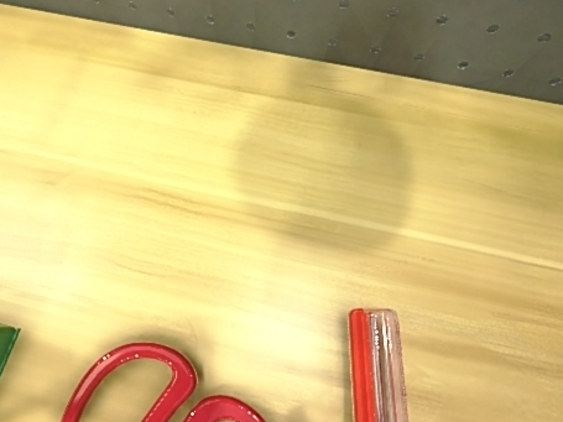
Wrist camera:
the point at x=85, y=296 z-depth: 6.5 in
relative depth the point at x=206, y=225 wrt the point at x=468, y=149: -1.3 in
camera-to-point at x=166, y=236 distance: 7.1 in
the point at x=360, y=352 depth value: 6.1 in
